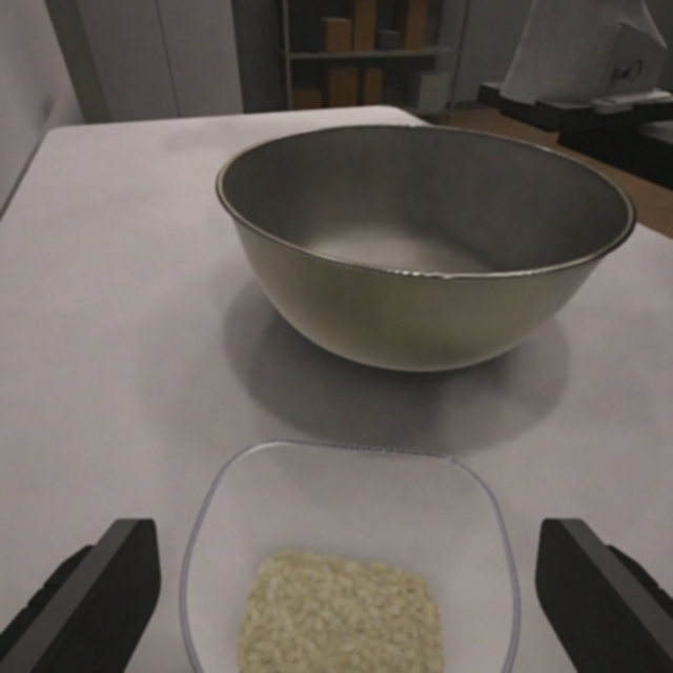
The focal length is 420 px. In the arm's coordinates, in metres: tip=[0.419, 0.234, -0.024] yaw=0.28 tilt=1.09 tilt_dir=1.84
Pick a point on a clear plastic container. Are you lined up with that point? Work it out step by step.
Clear plastic container: pixel (469, 538)
Spot straight below the gripper: (342, 608)
Offset right in the image ≈ 0.032 m
Offset up in the image ≈ 0.004 m
Image right, in the arm's axes = (cos(yaw), sin(yaw)) = (cos(0.28), sin(0.28)) = (0.961, 0.276)
Image up, in the arm's axes = (-sin(yaw), cos(yaw)) = (-0.276, 0.961)
Move = offset right × image right + offset up × image up = 0.032 × (0.961, 0.276) + 0.004 × (-0.276, 0.961) = (0.030, 0.013) m
Target = tip + move = (0.419, 0.234) + (0.030, 0.013) = (0.449, 0.247) m
Length of the move = √(0.030² + 0.013²) = 0.033 m
Lined up (within 0.02 m)? 0.033 ≥ 0.02, so no
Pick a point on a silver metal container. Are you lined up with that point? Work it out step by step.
Silver metal container: pixel (381, 283)
Spot straight below the gripper: (342, 608)
Offset right in the image ≈ 0.015 m
Offset up in the image ≈ 0.090 m
Image right, in the arm's axes = (cos(yaw), sin(yaw)) = (cos(0.28), sin(0.28)) = (0.961, 0.276)
Image up, in the arm's axes = (-sin(yaw), cos(yaw)) = (-0.276, 0.961)
Move = offset right × image right + offset up × image up = 0.015 × (0.961, 0.276) + 0.090 × (-0.276, 0.961) = (-0.010, 0.091) m
Target = tip + move = (0.419, 0.234) + (-0.010, 0.091) = (0.409, 0.325) m
Length of the move = √((-0.010)² + 0.091²) = 0.092 m
Lined up (within 0.02 m)? 0.092 ≥ 0.02, so no
